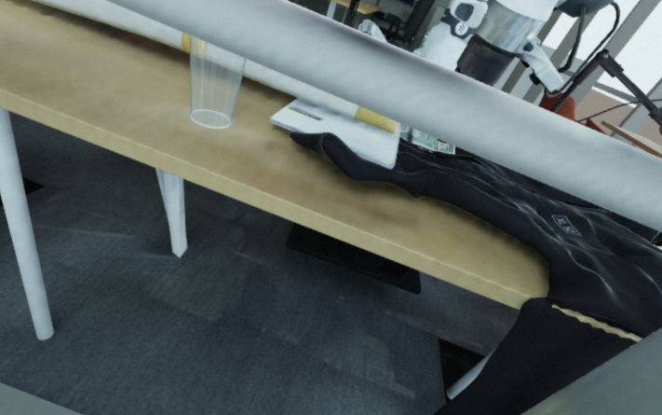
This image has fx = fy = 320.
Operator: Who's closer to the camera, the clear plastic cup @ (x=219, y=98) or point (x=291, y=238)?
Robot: The clear plastic cup @ (x=219, y=98).
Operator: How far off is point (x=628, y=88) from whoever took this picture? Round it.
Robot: 79cm.
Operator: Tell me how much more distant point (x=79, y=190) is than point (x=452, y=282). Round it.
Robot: 80cm.
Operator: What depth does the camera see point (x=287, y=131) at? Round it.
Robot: 50cm.
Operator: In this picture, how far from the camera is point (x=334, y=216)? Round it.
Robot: 37cm.
